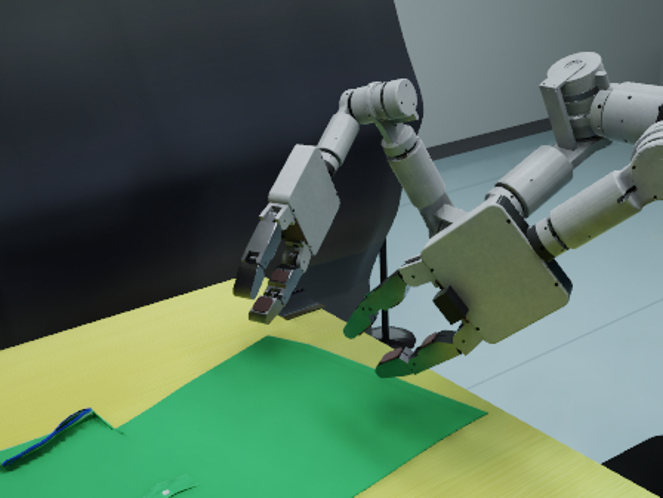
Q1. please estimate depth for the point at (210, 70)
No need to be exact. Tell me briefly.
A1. Approximately 1.9 m.

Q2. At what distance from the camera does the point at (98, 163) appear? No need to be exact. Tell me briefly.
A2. Maybe 1.7 m.

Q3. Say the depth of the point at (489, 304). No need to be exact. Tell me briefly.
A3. It's about 1.0 m away.

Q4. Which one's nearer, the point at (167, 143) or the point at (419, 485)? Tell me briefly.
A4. The point at (419, 485), it seems.

